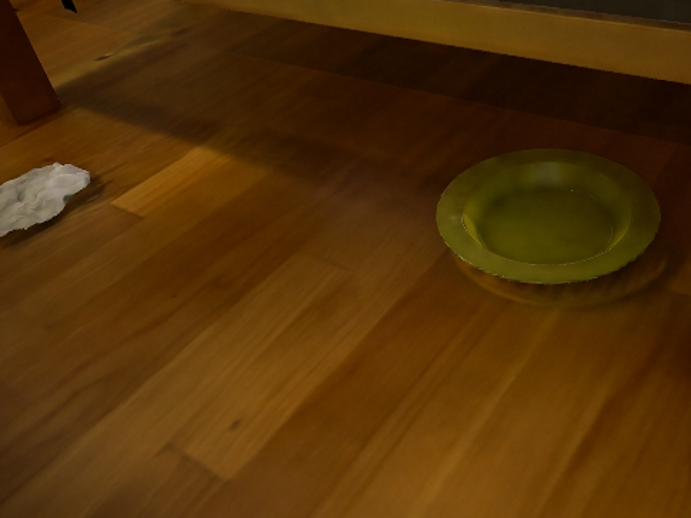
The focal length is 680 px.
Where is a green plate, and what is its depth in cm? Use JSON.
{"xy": [563, 194], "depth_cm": 59.7}
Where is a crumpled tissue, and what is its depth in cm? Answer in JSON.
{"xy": [23, 196], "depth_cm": 66.6}
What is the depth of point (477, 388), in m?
0.446
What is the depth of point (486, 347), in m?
0.473
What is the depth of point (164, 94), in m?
0.851
